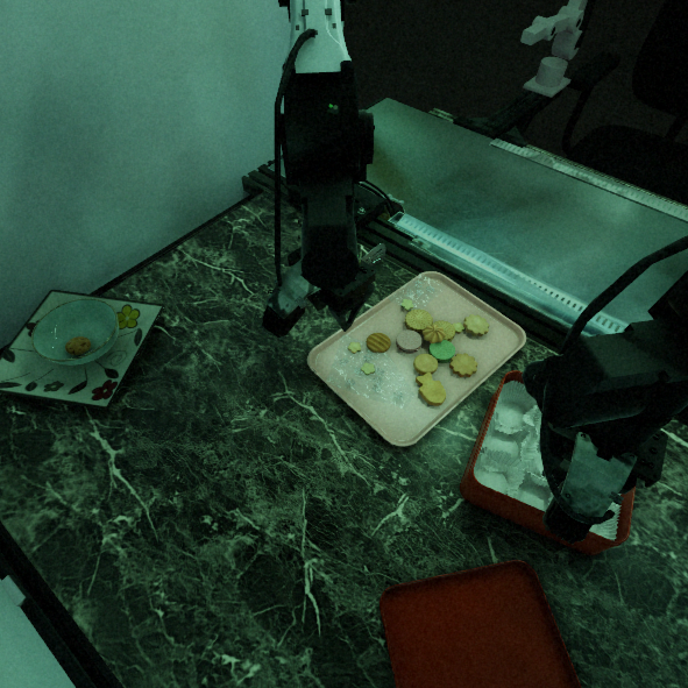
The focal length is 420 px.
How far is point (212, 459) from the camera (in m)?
0.569
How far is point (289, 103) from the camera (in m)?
0.366
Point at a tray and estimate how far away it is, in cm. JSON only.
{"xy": [453, 304], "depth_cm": 71.5}
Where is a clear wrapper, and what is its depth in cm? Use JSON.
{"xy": [369, 370], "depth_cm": 63.7}
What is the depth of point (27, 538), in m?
0.514
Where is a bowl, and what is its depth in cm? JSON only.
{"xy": [85, 323], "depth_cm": 67.6}
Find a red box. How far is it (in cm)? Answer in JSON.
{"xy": [469, 488], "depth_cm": 51.4}
